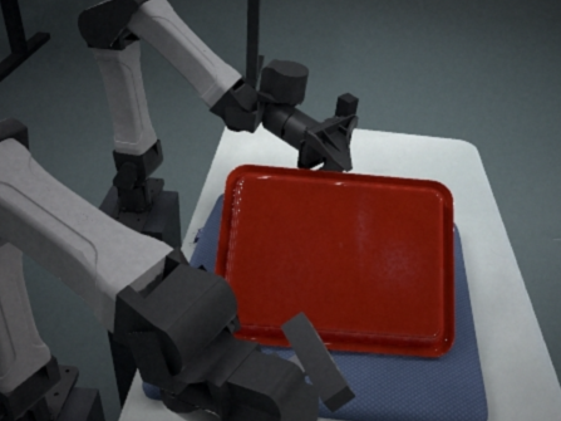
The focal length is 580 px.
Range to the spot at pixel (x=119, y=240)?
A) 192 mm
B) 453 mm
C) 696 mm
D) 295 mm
B

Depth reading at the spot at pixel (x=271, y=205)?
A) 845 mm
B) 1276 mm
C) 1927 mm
A

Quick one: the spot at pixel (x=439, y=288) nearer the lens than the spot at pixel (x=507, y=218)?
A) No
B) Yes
B

